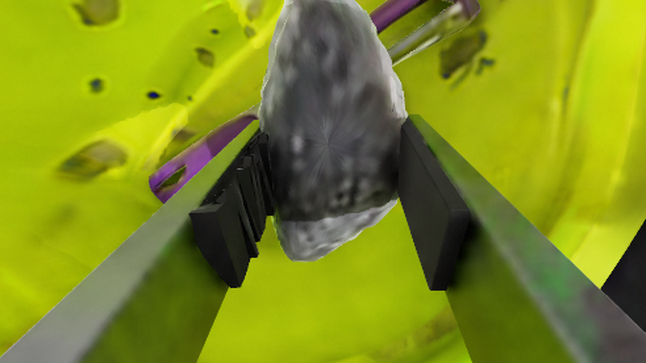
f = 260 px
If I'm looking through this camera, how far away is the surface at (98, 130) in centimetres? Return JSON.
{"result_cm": 13.6}

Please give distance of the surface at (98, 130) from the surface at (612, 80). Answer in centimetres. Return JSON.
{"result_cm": 20.5}

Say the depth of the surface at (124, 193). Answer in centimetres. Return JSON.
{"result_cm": 13.8}

